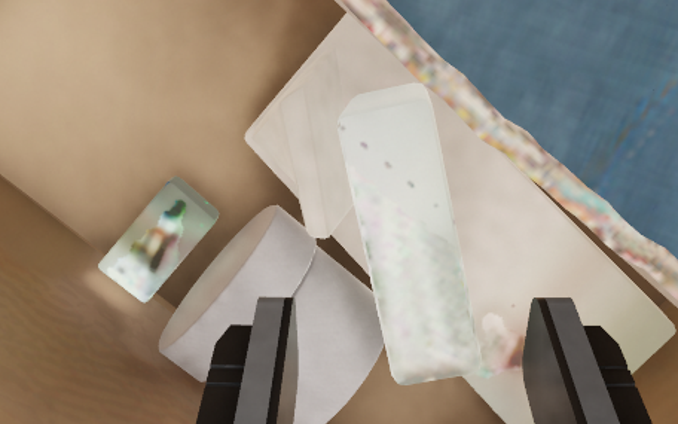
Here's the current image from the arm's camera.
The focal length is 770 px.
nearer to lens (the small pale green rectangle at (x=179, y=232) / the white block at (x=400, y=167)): white block
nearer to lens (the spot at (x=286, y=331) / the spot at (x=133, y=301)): spot at (x=286, y=331)
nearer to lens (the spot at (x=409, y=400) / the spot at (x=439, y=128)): spot at (x=439, y=128)
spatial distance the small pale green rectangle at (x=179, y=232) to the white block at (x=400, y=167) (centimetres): 9.6
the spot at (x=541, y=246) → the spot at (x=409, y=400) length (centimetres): 7.7
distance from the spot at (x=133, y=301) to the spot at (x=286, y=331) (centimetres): 12.3
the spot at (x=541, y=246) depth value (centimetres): 22.7
